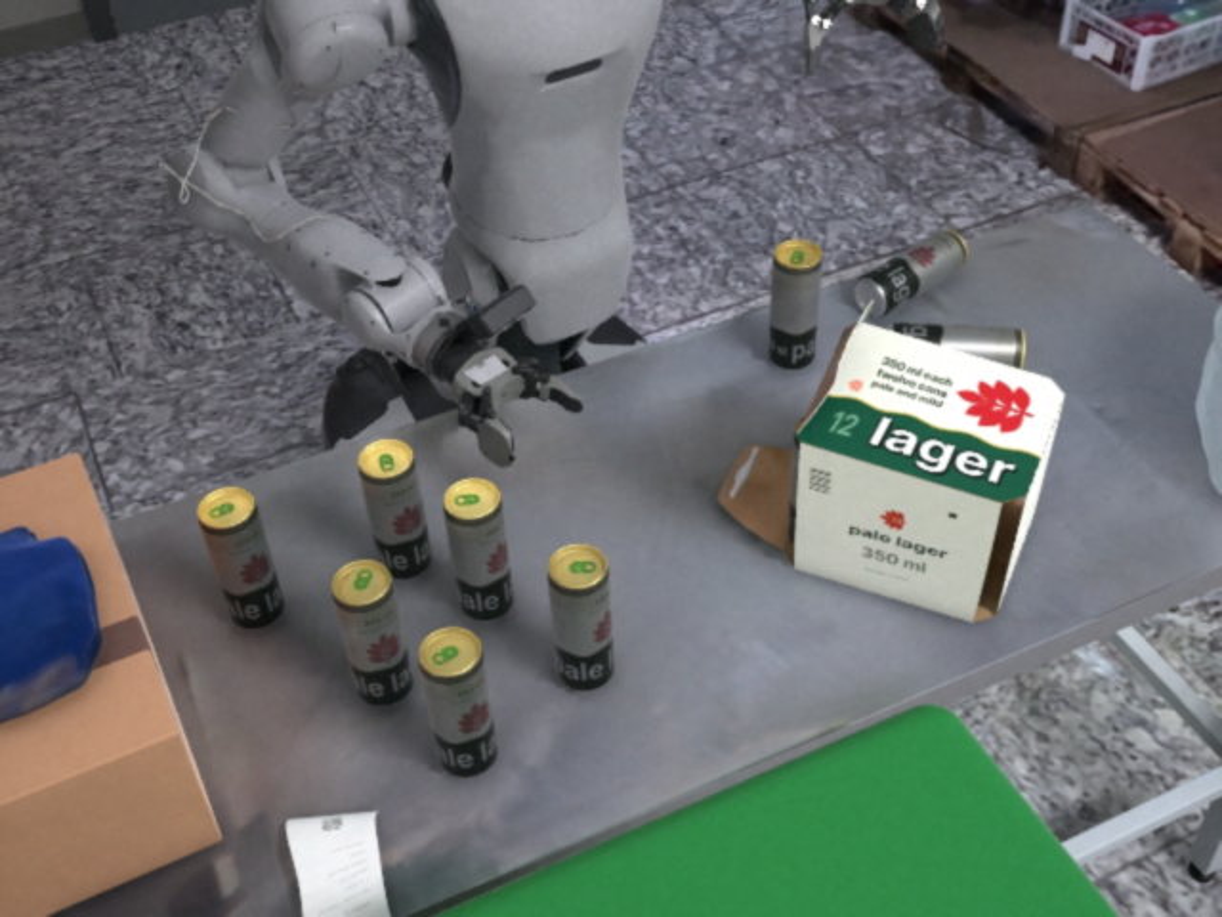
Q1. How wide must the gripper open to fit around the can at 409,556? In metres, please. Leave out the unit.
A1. 0.06

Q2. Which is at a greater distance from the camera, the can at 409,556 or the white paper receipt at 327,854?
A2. can

